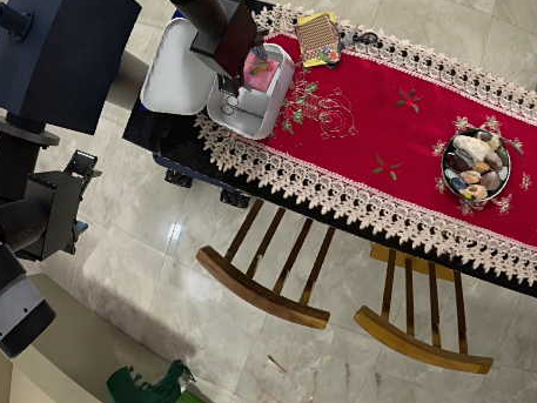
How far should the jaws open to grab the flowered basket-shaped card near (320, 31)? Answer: Approximately 3.3 in.
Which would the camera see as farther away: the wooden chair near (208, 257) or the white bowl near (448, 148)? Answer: The wooden chair is further.
